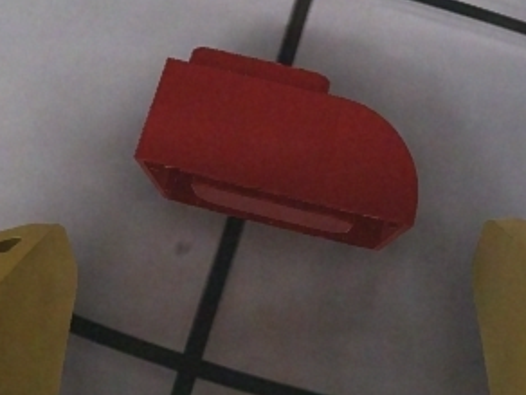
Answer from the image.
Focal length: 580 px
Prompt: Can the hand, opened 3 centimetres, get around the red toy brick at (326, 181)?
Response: nope

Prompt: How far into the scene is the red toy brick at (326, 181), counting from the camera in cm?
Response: 9.5 centimetres

